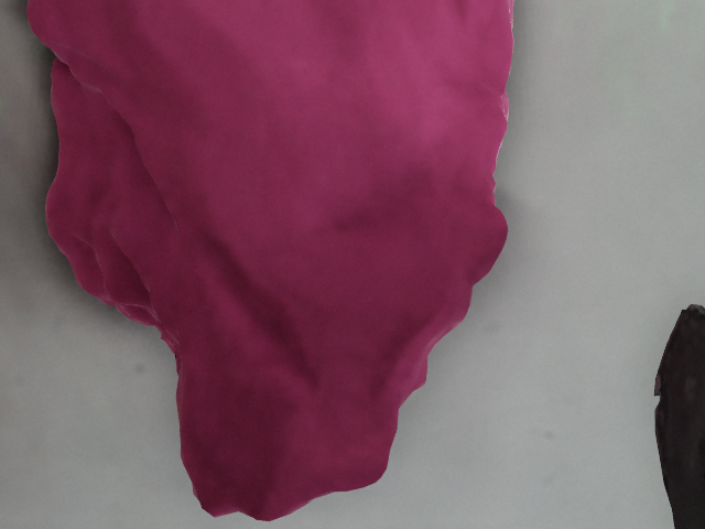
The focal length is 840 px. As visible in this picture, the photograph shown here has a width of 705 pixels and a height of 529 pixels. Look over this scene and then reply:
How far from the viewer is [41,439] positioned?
13.4cm

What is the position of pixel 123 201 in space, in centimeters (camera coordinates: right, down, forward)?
(-2.7, -0.7, 9.8)

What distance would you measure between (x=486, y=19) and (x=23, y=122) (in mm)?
63

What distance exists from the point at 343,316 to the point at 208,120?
0.024 m

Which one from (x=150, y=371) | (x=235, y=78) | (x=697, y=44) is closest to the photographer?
(x=235, y=78)

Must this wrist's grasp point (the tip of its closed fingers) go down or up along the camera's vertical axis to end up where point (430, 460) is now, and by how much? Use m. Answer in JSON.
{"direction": "down", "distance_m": 0.021}

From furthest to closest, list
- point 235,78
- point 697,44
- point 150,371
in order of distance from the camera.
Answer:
point 150,371 > point 697,44 > point 235,78

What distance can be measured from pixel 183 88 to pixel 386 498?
0.276 feet

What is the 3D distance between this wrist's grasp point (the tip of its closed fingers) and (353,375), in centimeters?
0.9

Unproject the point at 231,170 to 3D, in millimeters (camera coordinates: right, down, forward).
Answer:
(-12, -9, 84)

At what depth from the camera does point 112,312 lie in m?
0.125

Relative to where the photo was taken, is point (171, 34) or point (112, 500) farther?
point (112, 500)

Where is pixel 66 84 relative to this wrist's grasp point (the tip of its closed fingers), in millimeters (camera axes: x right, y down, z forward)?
(-27, -31, 4)

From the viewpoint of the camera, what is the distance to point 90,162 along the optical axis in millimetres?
101

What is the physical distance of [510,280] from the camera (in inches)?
4.87

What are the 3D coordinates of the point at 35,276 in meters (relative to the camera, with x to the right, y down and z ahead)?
(-0.046, 0.002, 0.122)

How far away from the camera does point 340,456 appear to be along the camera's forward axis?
0.084 meters

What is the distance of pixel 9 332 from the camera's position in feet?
0.413

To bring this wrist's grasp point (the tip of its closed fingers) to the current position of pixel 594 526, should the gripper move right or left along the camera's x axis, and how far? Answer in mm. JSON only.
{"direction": "right", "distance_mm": 47}

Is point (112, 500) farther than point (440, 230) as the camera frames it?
Yes

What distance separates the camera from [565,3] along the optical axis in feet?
0.350

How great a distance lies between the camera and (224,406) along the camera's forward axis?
3.40 inches

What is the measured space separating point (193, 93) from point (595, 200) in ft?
0.204

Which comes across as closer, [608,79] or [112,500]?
[608,79]

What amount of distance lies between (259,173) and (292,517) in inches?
3.08

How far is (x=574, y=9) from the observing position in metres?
0.107
